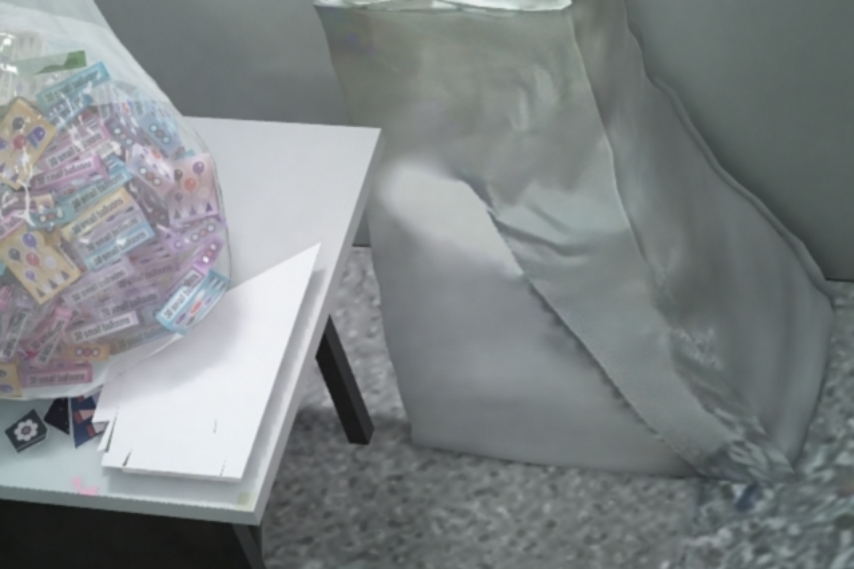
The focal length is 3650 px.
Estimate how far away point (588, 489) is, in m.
5.093
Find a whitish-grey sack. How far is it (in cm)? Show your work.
Pixel: (524, 120)
Endpoints: (371, 254), (727, 172)
Span in the image = √((727 - 371)² + (254 - 172)²) = 365 px
Real span ≈ 50.4 cm
Distance = focal length · real span / span in the image = 3650 · 50.4 / 365 = 504.0 cm
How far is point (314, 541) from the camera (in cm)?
516.0
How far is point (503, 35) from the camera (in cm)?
458.4
